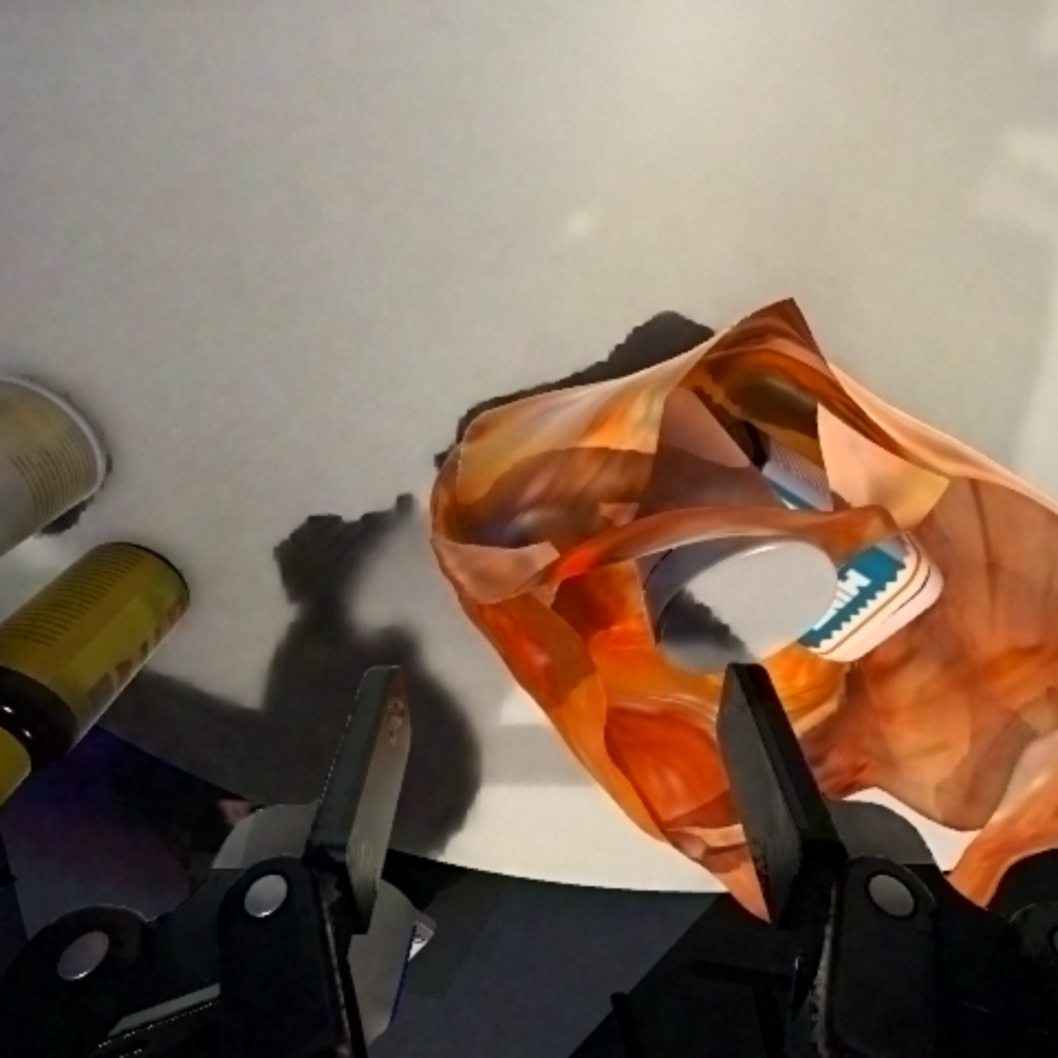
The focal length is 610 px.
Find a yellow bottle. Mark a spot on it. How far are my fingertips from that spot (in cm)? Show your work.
Where the fingertips would meet: at (562, 681), depth ~ 12.4 cm
Yellow bottle: at (106, 627), depth ~ 24.2 cm
Ahead = object depth - fingertip depth = 24.2 - 12.4 = 11.8 cm
Right of the fingertips ~ -17.7 cm
Down from the fingertips ~ 0.8 cm
Total distance = sqrt(ahead**2 + right**2 + down**2) = sqrt(11.8**2 + (-17.7)**2 + 0.8**2) = 21.3 cm
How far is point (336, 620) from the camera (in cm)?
29.9
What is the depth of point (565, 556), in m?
0.099
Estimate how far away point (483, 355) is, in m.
0.230
